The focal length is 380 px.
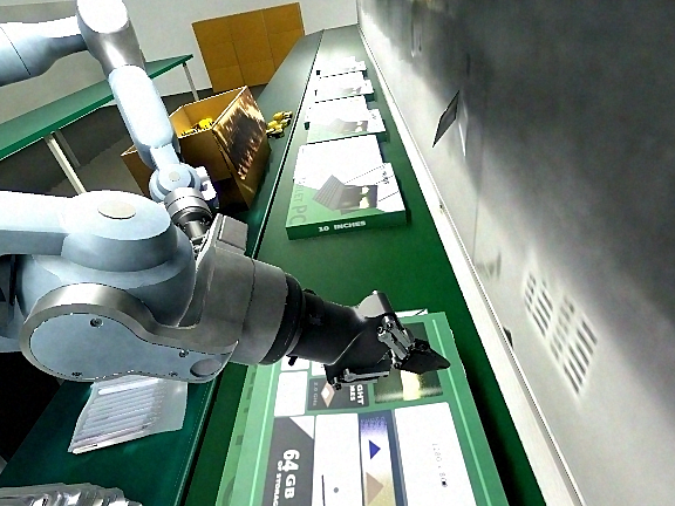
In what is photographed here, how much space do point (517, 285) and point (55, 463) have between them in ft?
2.229

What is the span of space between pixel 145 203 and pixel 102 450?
0.484 meters

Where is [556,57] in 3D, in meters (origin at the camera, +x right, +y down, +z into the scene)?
(0.187, -0.167, 0.324)

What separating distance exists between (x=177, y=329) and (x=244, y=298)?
0.146ft

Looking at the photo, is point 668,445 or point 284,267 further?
point 284,267

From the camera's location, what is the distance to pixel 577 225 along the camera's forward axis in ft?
1.055

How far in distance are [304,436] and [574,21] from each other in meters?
0.455

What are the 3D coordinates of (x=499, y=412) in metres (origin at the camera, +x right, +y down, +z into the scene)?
(0.203, 0.200, 0.475)

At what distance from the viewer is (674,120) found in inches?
8.32

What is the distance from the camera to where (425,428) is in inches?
15.82

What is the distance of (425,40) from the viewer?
2.761 feet

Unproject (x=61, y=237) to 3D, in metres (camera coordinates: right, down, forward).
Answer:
(-0.138, -0.008, 0.191)

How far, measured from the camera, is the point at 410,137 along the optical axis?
124.4 centimetres

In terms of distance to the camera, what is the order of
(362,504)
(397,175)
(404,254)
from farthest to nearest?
(397,175) → (404,254) → (362,504)

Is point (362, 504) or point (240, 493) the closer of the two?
point (362, 504)

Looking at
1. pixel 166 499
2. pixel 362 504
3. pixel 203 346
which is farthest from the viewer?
pixel 166 499

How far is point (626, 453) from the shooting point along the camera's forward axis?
29.0cm

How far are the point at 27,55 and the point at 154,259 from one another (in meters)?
0.720

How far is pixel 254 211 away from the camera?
3.377 feet

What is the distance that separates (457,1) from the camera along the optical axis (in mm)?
581

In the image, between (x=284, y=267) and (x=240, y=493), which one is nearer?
(x=240, y=493)

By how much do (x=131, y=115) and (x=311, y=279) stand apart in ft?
1.435

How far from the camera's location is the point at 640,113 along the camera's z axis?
236 millimetres
